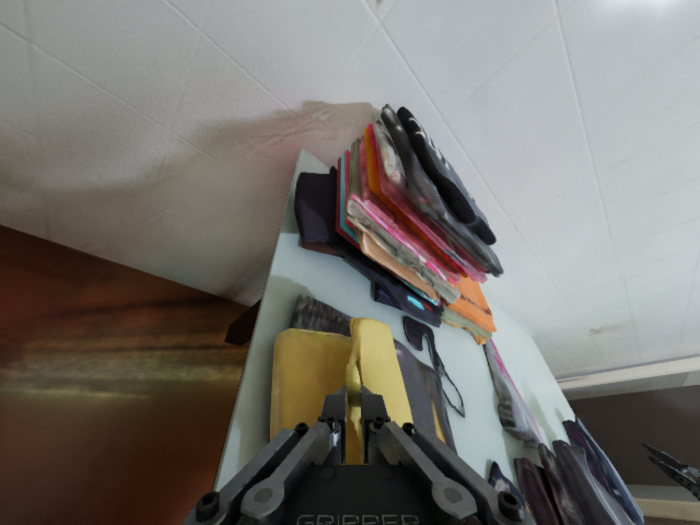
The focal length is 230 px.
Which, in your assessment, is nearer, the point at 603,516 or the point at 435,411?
the point at 435,411

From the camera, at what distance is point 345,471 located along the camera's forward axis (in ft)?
0.254

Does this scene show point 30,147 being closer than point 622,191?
Yes

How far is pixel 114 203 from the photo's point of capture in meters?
0.585

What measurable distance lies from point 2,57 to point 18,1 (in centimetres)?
10.7

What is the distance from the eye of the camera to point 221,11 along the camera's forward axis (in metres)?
0.338

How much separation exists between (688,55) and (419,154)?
55.6 cm

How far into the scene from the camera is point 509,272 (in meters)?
0.867

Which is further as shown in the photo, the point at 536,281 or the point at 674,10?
the point at 536,281

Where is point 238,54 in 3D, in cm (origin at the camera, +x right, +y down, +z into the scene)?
(-18.4, -34.5, 37.4)

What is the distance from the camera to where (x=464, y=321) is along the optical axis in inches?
21.84

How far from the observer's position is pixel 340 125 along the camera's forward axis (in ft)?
1.508

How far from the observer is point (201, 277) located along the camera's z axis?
836 mm

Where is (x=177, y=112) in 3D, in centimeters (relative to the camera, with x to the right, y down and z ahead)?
(-33.2, -29.0, 43.5)

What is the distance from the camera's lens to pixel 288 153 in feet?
1.639

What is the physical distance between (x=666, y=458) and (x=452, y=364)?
0.638 metres

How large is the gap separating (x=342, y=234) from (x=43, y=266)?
920 mm
